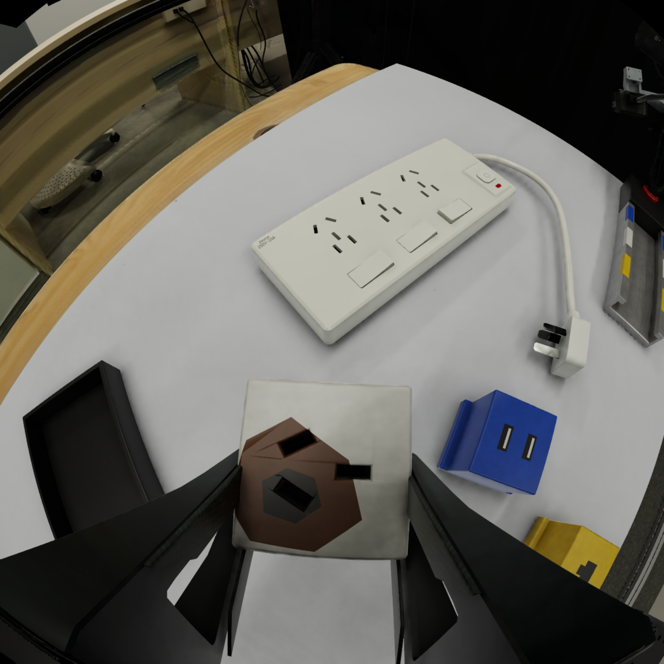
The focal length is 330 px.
- From the camera's point of view, is the white plug at pixel 565,366 more than 0.089 meters away? Reply YES or NO.
= YES
- How far off is the blue block at pixel 494,427 from the white plug at pixel 565,366 in meters? Just the number.
= 0.083
- Report the depth value at the white block at pixel 298,433. I need it in meters. Just the number.
= 0.080
- depth check: the white power cord at pixel 568,267 vs the blue block at pixel 494,427, which is farther
= white power cord
- Am I right that the spot at 487,262 is closer to the camera than the spot at 42,175, or not? Reply YES or NO.
= YES
- Is the spot at 539,61 nearer the camera than the white power strip at pixel 349,230 is? Reply YES or NO.
= NO
